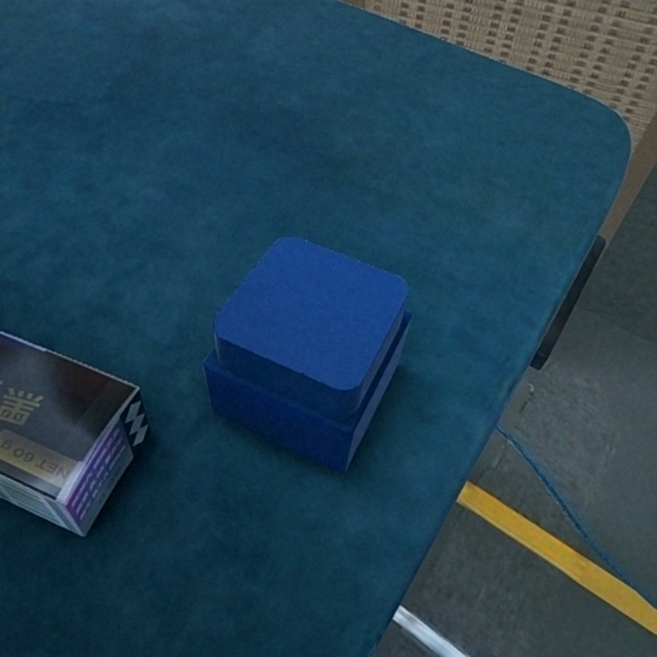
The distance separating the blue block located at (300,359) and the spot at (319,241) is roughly 13 centimetres.
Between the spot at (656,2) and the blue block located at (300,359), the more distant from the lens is the spot at (656,2).
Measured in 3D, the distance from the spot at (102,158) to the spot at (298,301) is 21 centimetres.
